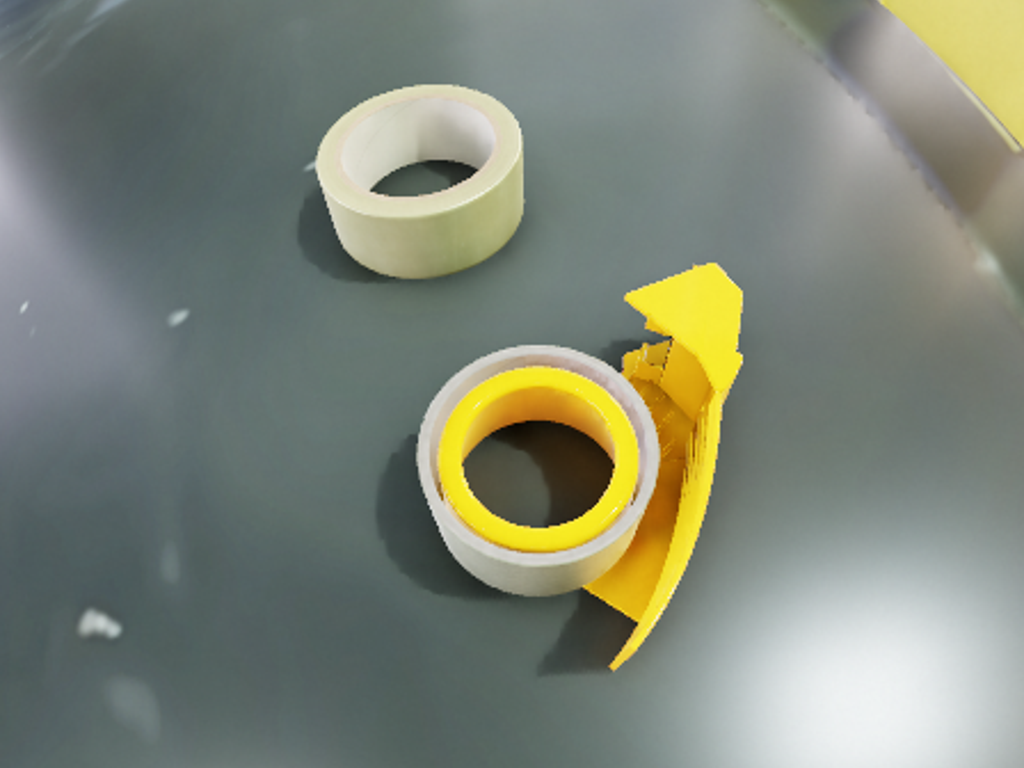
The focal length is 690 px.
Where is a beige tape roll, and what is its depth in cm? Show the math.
Location: (462, 133)
Opposite edges: (331, 212), (521, 149)
Size in pixels = √((521 - 331)² + (212 - 149)²) = 200 px
True size ≈ 9.5 cm
Distance = focal length × true size / size in pixels = 690 × 9.5 / 200 = 32.8 cm
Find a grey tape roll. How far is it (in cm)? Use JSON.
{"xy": [499, 563], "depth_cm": 22.5}
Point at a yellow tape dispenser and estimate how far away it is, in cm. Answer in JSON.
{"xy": [686, 302], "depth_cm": 25.2}
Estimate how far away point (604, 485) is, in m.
0.28
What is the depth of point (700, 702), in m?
0.24
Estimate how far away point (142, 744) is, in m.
0.24
